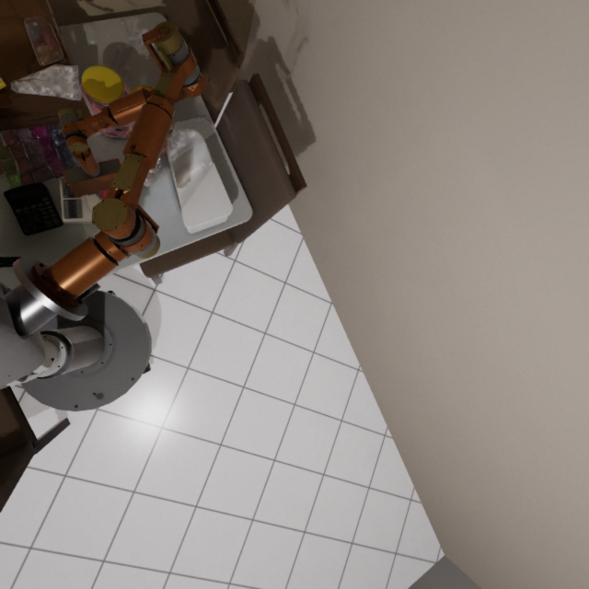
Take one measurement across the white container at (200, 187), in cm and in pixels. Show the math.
Actual size ~ 36.9 cm
Edges: (187, 120), (209, 227)
Size in pixels = sqrt((209 - 187)**2 + (227 - 120)**2) = 109 px
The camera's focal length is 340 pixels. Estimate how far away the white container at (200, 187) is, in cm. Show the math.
Depth = focal length * actual size / size in pixels = 340 * 36.9 / 109 = 115.1 cm
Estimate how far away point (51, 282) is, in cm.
68.2
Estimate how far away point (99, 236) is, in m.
0.710
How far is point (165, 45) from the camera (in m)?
0.707
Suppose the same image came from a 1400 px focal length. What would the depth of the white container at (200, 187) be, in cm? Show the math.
Depth = focal length * actual size / size in pixels = 1400 * 36.9 / 109 = 473.9 cm
